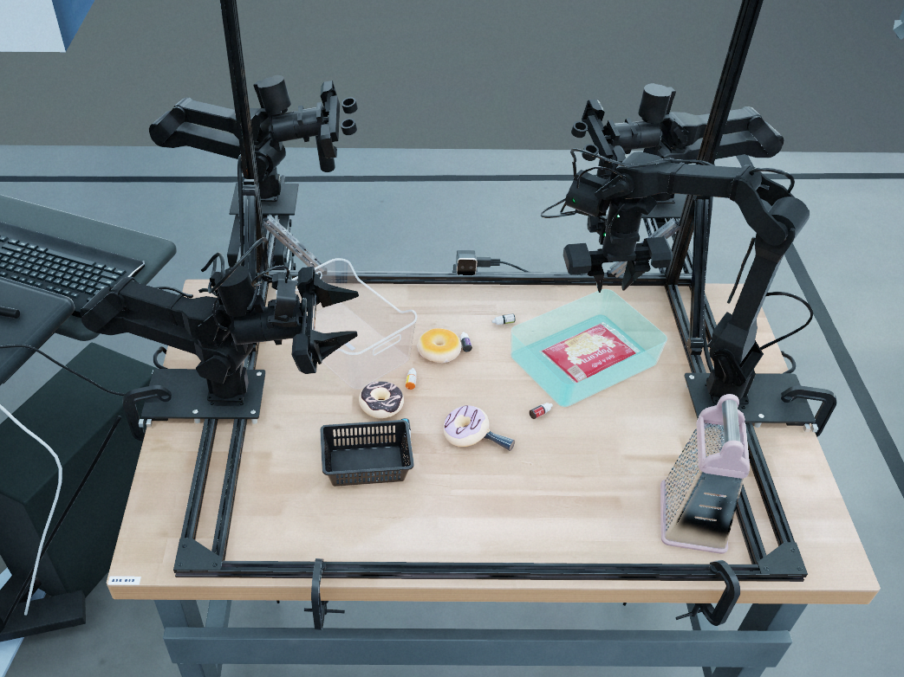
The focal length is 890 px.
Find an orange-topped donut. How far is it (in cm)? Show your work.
Pixel: (435, 338)
Edges: (416, 345), (461, 345)
Span in the image = 461 − 416 = 45 px
Physical span ≈ 8.6 cm
Depth = focal length × physical span / span in the image = 890 × 8.6 / 45 = 170.1 cm
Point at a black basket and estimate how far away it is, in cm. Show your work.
Pixel: (354, 465)
Edges: (321, 456), (411, 450)
Span in the image = √((411 − 321)² + (456 − 450)²) = 90 px
Physical span ≈ 15.3 cm
Depth = focal length × physical span / span in the image = 890 × 15.3 / 90 = 151.3 cm
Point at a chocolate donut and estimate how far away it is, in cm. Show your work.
Pixel: (393, 407)
Edges: (359, 399), (403, 399)
Span in the image = 403 − 359 = 44 px
Physical span ≈ 8.2 cm
Depth = focal length × physical span / span in the image = 890 × 8.2 / 44 = 165.9 cm
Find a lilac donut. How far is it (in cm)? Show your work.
Pixel: (471, 437)
Edges: (445, 436), (486, 415)
Span in the image = √((486 − 445)² + (436 − 415)²) = 46 px
Physical span ≈ 8.2 cm
Depth = focal length × physical span / span in the image = 890 × 8.2 / 46 = 158.7 cm
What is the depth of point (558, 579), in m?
1.408
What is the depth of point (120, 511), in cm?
239.4
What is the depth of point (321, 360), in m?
1.448
